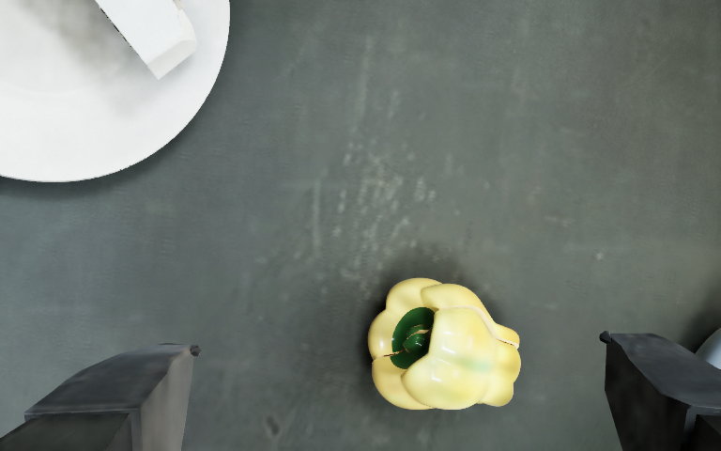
Where along the depth axis is pixel (53, 57), counting from the camera, in cm? Leave out the unit.

29.7

Which of pixel (618, 136) and pixel (501, 379) is at the greater distance from the camera?

pixel (618, 136)

Can you tell how far pixel (345, 101) is from the camera, in cm? Leave out the unit.

34.4

